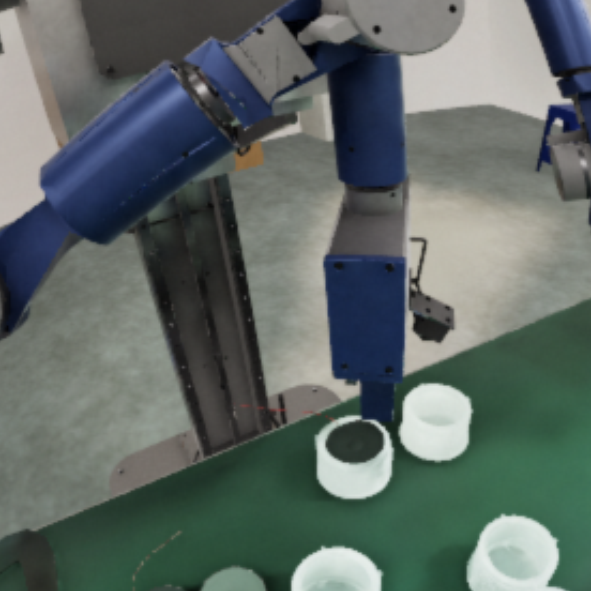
Input: I need to know which is nearer the camera, point (395, 116) or point (570, 88).
Output: Point (395, 116)
Input: How far away from the viewer does point (386, 442) sit?
Output: 44.3 centimeters
Input: Can you tell how far point (243, 108) is from the camera?
Output: 25.6 centimeters
Input: Next, the distance between point (135, 56) and point (219, 354).
Output: 55.3 centimeters
Input: Which is farther from the spot the photo was taken from, point (135, 56) or point (219, 354)?
Output: Point (219, 354)
Input: How far is point (168, 39) from where the picture was taken?
Output: 38.4 centimeters
Input: Point (386, 442) to point (168, 39), how far?
Output: 36.6 centimeters
